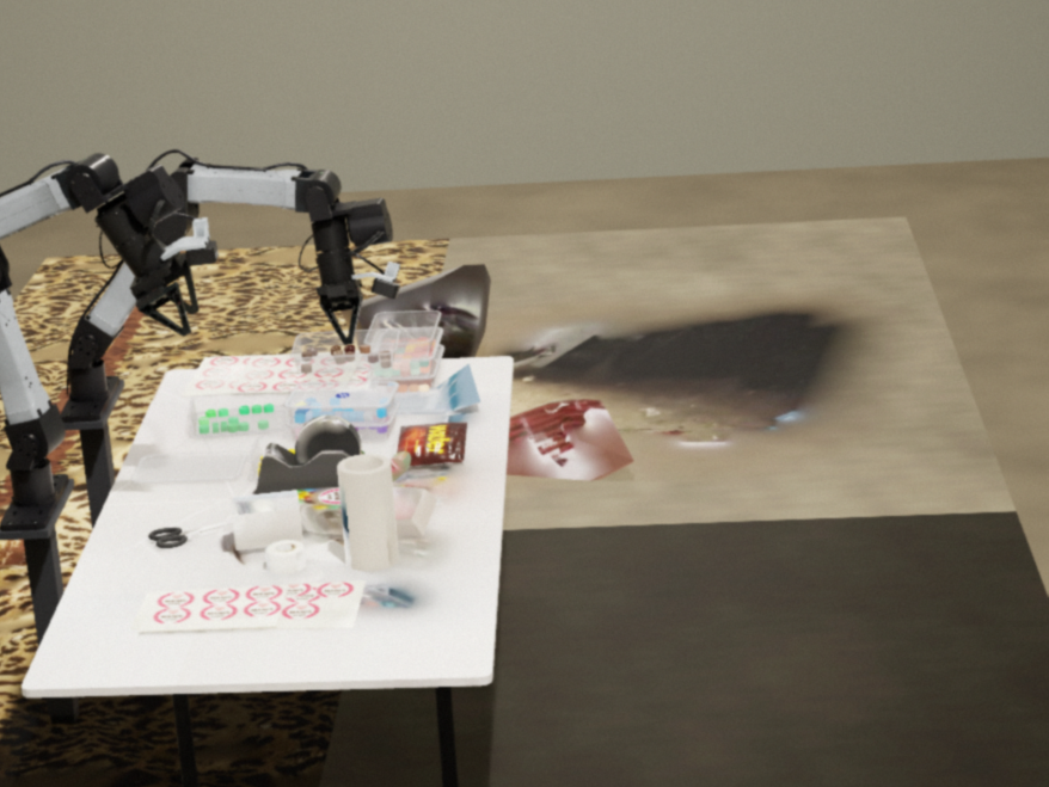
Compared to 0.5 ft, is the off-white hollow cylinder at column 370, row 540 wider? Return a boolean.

false

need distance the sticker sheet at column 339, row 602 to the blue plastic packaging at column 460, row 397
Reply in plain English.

Straight line: 2.5 ft.

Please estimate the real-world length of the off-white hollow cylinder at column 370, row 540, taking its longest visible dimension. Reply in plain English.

Around 0.5 ft long.

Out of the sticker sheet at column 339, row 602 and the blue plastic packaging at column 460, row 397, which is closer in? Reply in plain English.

The sticker sheet is the nearer one.

